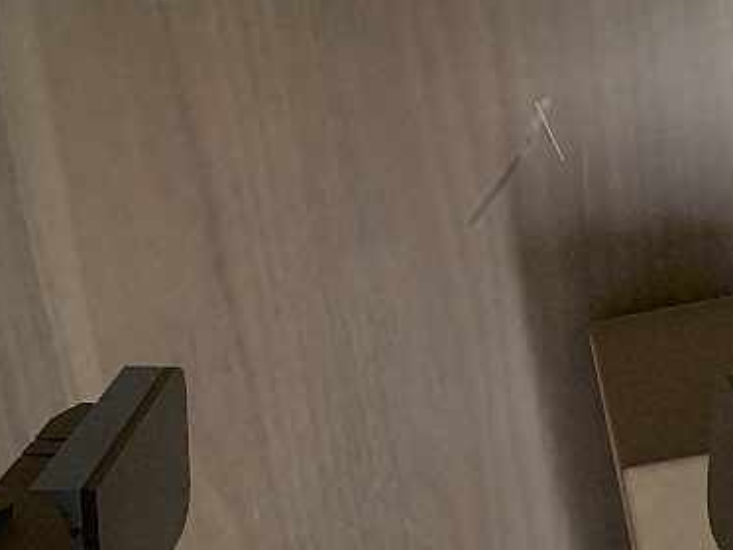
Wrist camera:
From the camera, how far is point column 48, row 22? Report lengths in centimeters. Its depth is about 29.9 cm.
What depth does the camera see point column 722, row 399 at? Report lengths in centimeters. Estimated at 14.5 cm.
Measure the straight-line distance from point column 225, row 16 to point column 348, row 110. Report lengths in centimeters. I'd say 3.9 cm.
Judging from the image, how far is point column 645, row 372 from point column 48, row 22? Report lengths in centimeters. Close to 17.0 cm.
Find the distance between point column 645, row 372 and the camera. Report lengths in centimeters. About 26.4 cm from the camera.
